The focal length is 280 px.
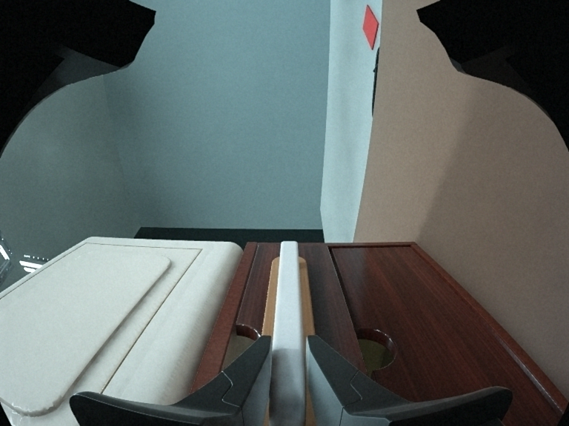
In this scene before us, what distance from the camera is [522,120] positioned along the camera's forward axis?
134mm

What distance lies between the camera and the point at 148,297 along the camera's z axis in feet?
0.627

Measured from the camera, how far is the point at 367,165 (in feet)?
1.804

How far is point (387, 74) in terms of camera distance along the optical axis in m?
0.392

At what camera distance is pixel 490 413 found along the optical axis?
0.033 metres

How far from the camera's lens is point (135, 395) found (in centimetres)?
10.3

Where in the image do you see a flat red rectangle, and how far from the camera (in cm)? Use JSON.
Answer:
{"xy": [372, 29], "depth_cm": 46.1}

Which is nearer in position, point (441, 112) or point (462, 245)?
point (462, 245)

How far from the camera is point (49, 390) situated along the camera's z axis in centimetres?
8.5

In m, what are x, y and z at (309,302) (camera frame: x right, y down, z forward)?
(0.017, 0.062, 0.186)

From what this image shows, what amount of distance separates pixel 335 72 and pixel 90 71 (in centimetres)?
107.7

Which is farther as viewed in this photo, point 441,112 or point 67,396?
point 441,112

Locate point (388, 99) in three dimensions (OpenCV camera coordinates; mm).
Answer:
(166, -182, 401)

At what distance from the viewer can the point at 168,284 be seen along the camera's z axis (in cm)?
21.3

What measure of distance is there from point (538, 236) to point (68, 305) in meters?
0.330

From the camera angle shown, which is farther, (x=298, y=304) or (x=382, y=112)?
(x=382, y=112)

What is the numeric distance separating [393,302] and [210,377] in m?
0.146

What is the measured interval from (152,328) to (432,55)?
36.2cm
